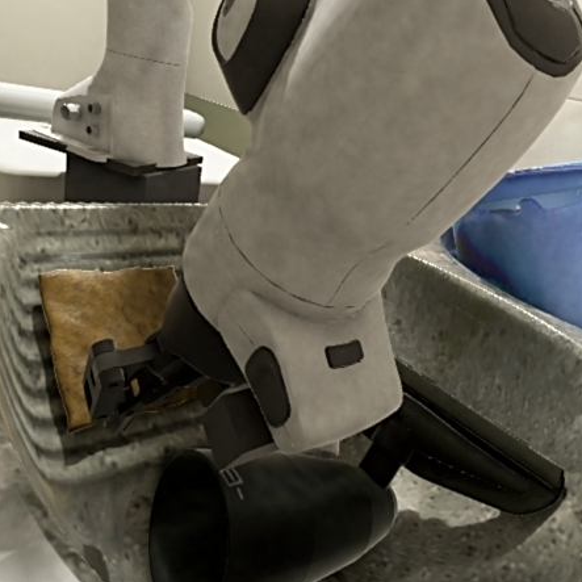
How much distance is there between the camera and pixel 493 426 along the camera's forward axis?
0.424 meters

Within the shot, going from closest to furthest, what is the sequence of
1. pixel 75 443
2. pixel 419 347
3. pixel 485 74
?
pixel 485 74 < pixel 75 443 < pixel 419 347

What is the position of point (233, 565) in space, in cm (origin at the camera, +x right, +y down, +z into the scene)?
(-3.3, 16.1, 30.8)

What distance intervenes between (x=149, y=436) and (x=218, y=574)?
0.114m

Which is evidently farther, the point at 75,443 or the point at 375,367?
the point at 75,443

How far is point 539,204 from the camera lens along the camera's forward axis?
51.0cm

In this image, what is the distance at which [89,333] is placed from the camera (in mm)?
401

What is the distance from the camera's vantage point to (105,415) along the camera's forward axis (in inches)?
11.90

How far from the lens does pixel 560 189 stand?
0.503m

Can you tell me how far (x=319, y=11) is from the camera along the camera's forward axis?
0.526ft

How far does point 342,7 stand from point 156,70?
0.581m

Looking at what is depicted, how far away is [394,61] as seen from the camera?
5.17 inches

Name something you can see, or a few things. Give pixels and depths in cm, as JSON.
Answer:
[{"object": "black vacuum dust cup", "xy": [248, 548], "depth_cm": 31.7}, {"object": "black vacuum floor nozzle", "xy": [411, 436], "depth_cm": 43.8}]

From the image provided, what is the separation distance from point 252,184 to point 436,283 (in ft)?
1.367

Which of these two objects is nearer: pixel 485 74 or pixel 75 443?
pixel 485 74

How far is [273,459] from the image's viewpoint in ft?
1.234

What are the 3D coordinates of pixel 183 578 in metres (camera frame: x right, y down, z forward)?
(-0.076, 0.205, 0.377)

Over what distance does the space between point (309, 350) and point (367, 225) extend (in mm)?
64
